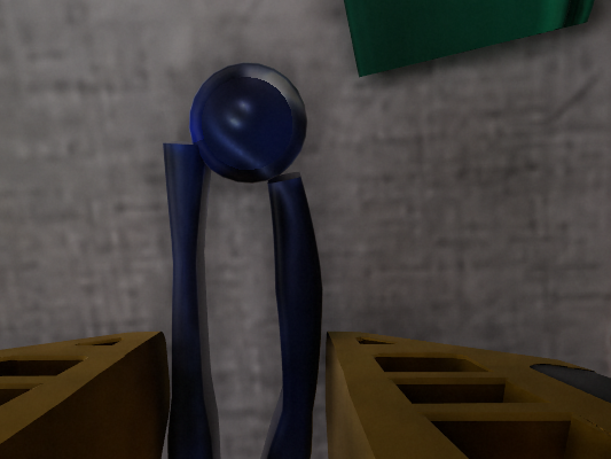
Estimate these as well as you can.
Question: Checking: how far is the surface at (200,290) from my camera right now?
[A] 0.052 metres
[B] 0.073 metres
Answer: B

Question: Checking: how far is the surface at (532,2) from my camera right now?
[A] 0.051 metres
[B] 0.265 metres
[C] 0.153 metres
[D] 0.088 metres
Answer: D

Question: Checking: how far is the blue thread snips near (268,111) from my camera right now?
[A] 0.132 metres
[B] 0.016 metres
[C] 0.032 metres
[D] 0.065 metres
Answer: D

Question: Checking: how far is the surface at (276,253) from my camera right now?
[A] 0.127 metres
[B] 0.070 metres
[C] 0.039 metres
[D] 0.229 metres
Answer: B

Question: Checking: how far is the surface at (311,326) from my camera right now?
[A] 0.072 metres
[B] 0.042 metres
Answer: A

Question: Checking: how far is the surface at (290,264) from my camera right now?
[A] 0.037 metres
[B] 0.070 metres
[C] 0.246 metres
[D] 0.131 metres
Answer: B

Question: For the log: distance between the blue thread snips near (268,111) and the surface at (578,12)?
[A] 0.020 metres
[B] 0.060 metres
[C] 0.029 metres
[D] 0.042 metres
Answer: B

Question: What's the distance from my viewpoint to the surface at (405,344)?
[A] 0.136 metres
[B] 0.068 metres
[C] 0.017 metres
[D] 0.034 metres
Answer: B

